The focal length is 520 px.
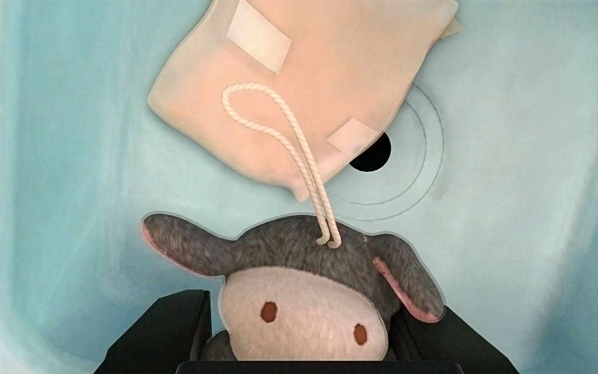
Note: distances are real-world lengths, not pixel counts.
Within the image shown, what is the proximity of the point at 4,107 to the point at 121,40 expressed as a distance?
0.055 m

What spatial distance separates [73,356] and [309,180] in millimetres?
112

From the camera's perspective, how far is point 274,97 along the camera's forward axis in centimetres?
9.5

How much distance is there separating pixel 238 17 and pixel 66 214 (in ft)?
0.282

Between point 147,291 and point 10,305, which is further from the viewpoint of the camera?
point 147,291

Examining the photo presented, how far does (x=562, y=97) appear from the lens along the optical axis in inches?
7.52

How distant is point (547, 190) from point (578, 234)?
22mm

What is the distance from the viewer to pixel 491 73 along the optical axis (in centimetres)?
18.9

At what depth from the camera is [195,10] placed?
7.22 inches

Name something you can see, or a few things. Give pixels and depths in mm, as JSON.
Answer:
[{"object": "grey plush mouse", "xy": [328, 314], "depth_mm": 96}]

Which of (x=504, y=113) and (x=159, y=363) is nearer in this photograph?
(x=159, y=363)

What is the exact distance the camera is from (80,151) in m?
0.174

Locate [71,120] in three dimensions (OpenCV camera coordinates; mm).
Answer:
(-72, -21, 165)

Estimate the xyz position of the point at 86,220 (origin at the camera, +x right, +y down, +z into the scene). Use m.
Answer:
(-0.076, 0.012, 0.186)

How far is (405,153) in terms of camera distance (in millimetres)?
198

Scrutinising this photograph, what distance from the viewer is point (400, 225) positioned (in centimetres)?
20.4

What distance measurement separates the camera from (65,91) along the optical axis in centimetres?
15.9

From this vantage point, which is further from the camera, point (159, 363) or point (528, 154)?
point (528, 154)
